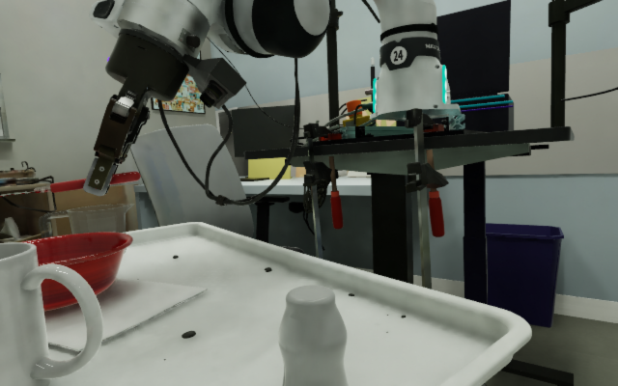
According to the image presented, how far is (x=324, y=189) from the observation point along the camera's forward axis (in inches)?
33.52

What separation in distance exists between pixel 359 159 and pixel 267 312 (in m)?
0.443

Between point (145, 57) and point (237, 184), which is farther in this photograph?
point (237, 184)

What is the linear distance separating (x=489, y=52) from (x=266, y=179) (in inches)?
58.62

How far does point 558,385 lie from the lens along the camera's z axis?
4.359 ft

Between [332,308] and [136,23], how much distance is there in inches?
13.66

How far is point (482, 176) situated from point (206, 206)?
47.14 inches

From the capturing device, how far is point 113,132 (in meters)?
0.367

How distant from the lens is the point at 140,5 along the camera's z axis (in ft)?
1.246

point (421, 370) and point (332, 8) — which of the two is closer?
point (421, 370)

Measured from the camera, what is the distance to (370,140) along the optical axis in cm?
68.0

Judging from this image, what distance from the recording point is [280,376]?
0.250 meters

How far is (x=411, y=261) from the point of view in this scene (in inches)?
28.92

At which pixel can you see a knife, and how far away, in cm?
(54, 187), 39.0 cm

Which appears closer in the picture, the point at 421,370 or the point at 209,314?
the point at 421,370

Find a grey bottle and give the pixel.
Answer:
[316,349]

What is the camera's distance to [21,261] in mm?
229

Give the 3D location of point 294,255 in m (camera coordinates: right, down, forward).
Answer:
(-0.019, 0.080, 0.477)

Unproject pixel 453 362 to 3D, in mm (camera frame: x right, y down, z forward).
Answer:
(99, 117, 256)
